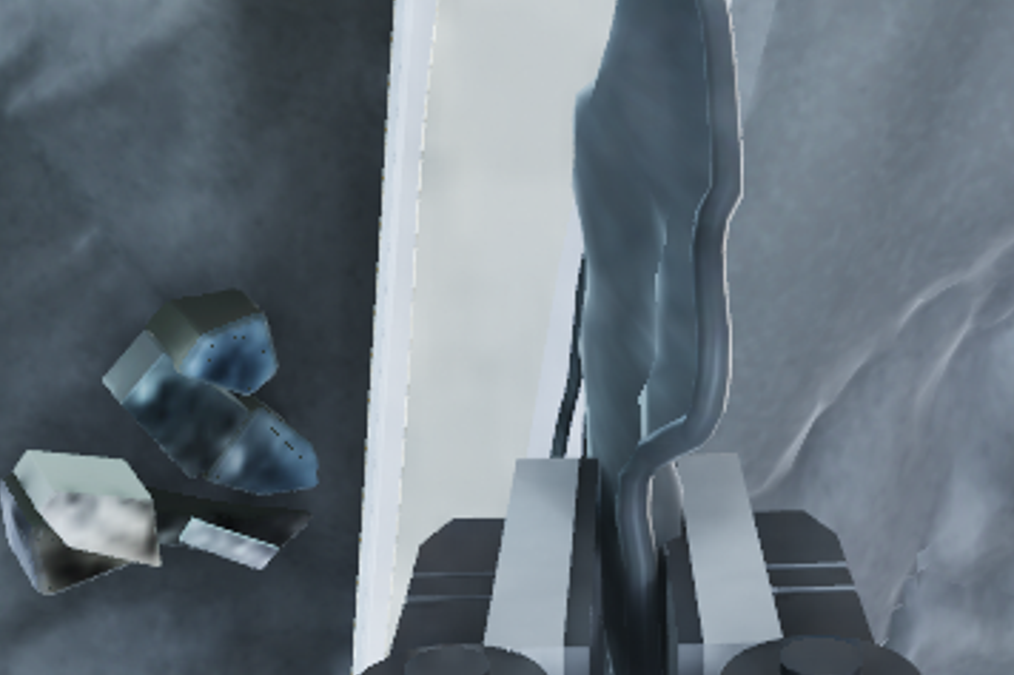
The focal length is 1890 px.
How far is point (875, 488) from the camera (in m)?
0.320
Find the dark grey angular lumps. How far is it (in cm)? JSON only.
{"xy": [189, 394], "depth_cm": 32.6}
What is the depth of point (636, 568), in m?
0.130
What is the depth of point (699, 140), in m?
0.135
